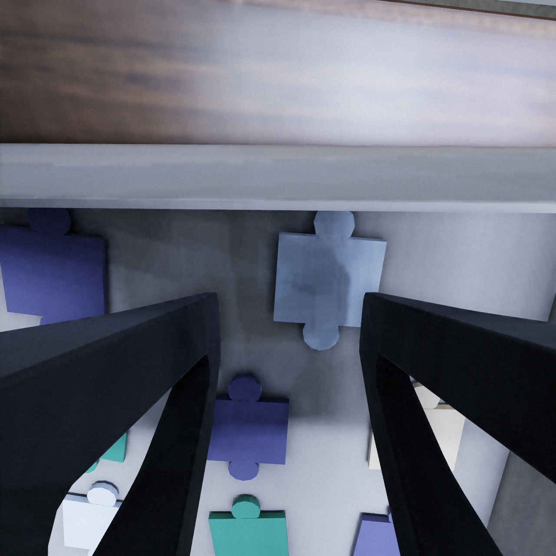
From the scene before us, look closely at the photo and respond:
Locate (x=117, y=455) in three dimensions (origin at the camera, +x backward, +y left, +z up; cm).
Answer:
(-12.0, 4.6, -5.1)

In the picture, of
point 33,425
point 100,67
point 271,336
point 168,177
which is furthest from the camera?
point 271,336

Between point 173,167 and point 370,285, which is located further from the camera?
point 370,285

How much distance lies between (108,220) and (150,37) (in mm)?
39

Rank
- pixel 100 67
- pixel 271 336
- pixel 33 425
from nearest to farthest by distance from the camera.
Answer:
pixel 33 425
pixel 100 67
pixel 271 336

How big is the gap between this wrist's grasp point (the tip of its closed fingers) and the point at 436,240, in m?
0.039

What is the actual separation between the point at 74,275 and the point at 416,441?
3.21 inches

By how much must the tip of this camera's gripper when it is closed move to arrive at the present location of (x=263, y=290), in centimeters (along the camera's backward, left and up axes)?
(-1.3, 0.6, 0.6)

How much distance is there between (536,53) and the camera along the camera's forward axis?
0.267ft

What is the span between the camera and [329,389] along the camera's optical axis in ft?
0.369

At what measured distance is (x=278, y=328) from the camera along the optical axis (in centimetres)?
10.5

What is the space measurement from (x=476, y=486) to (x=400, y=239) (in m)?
0.083

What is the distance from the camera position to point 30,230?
9.4 centimetres

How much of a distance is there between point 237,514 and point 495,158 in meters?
0.121

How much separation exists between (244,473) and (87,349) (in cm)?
10.4

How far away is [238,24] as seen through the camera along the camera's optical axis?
81 mm

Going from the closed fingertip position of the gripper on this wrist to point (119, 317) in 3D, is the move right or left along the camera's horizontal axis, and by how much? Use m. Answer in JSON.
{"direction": "left", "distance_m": 0.020}

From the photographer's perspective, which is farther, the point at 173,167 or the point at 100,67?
the point at 100,67

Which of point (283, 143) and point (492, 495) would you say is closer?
point (283, 143)

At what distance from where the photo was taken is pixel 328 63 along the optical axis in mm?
83

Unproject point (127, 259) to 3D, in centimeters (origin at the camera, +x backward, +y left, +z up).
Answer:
(-9.9, 3.6, 0.4)

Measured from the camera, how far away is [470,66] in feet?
0.271

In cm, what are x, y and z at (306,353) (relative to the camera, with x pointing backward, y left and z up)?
(-10.8, -0.7, -2.0)

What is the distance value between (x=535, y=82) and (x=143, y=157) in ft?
0.255

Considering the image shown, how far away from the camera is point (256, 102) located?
86 mm

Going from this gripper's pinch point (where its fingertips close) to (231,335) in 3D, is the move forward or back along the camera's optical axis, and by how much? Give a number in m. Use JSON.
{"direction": "forward", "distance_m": 0.019}

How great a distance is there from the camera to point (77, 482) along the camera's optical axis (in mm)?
129
